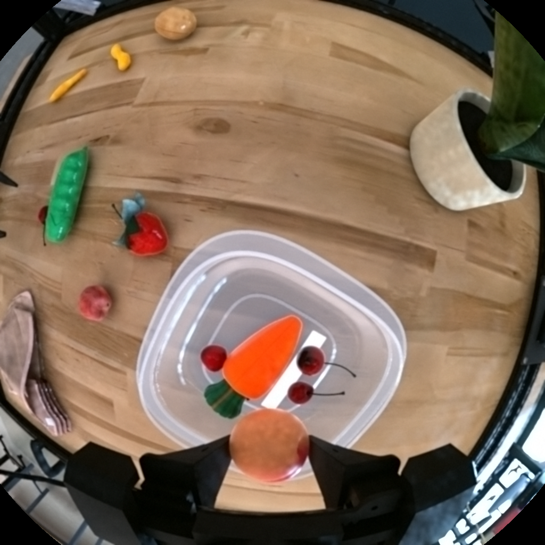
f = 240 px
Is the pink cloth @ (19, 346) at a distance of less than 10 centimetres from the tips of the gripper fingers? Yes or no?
no
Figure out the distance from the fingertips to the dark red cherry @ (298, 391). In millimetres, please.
roughly 44 millimetres
